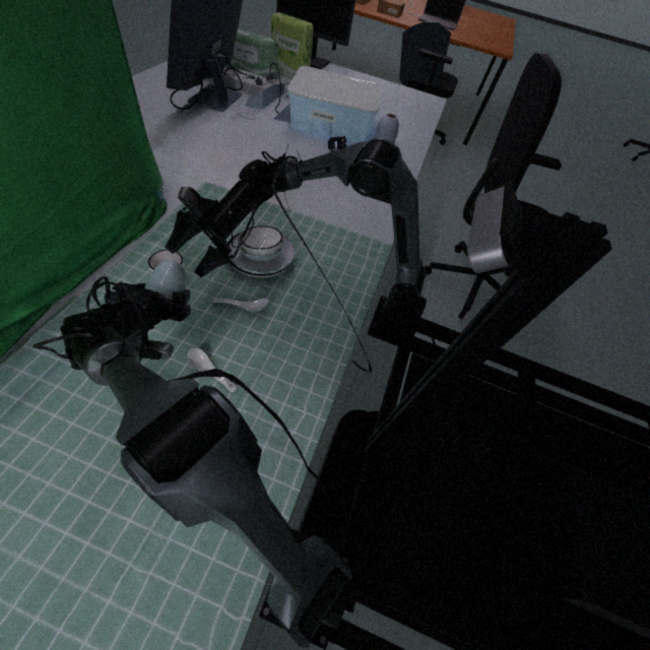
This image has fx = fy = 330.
The estimated depth of the storage box at (360, 96) from the camera is 133.3 cm.
The white bowl at (259, 236) has a depth from the camera of 91.0 cm.
Measured from the camera, pixel (222, 432) is 30.4 cm away.
